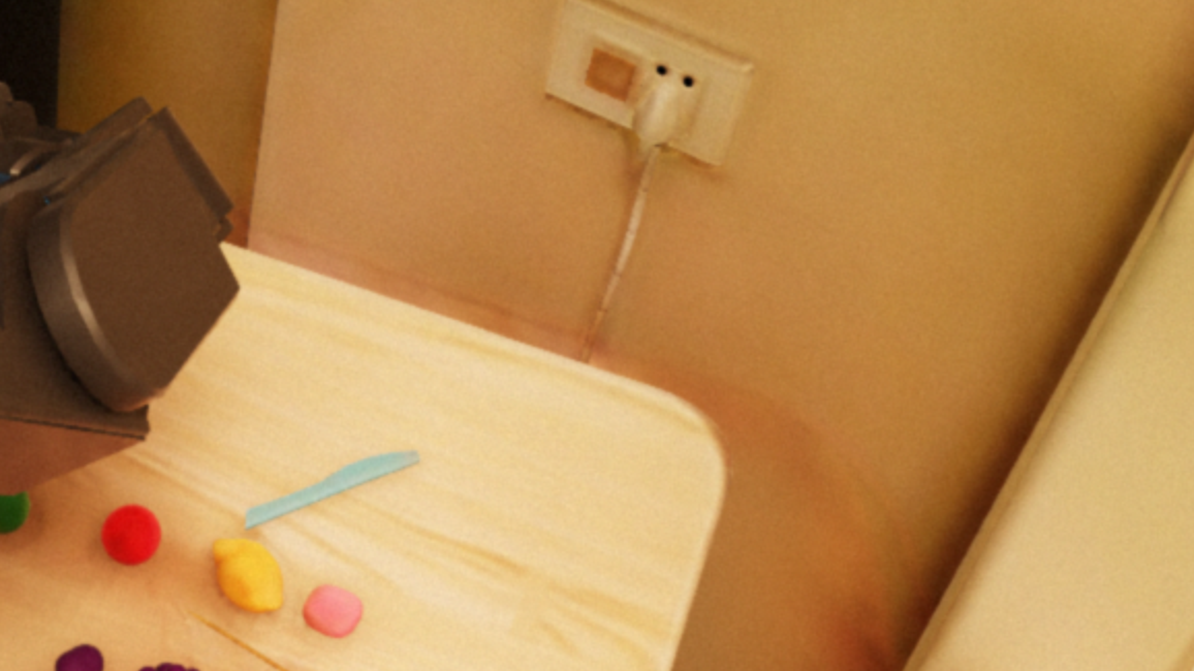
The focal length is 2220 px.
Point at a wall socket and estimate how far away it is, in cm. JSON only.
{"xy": [595, 46], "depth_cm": 129.3}
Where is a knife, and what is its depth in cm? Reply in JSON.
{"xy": [399, 459], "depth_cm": 115.7}
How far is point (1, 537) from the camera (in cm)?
109.9
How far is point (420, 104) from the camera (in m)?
1.400
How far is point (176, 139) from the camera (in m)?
1.049
